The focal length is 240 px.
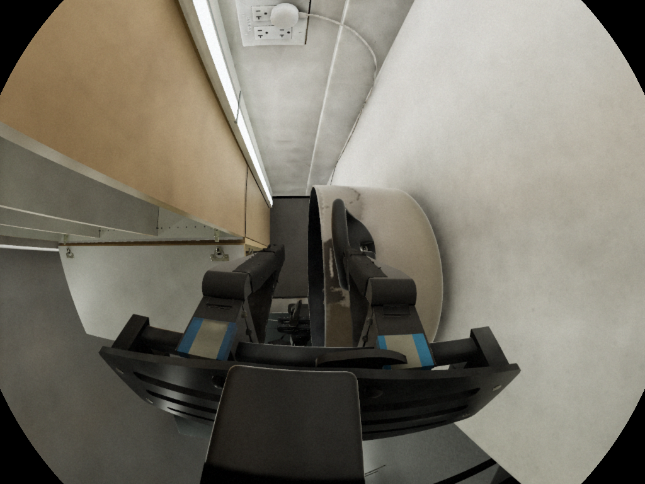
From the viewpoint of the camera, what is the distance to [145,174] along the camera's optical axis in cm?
19.5

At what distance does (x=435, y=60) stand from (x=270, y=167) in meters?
0.882

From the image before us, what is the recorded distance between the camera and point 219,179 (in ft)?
1.494

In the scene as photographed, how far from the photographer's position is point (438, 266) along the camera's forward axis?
0.809 feet

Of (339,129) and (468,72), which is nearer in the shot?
(468,72)

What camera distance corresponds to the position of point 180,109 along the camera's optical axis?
0.250m

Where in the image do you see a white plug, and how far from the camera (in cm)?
(280,16), 25.8 cm

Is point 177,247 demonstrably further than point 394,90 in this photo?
Yes

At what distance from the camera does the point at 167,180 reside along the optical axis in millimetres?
243

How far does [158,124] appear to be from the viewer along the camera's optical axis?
0.204 metres

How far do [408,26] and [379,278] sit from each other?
1.378 ft

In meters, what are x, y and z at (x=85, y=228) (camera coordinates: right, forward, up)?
(-0.818, 0.561, 0.047)

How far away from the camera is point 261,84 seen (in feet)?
1.543

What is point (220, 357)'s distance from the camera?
6.2cm

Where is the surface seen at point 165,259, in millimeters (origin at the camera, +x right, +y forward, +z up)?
(-517, 692, -57)

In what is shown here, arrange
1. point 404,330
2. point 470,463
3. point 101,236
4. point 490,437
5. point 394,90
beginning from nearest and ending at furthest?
point 404,330, point 490,437, point 394,90, point 101,236, point 470,463

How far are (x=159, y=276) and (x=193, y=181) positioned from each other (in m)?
0.567

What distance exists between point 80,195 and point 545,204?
69.3 cm
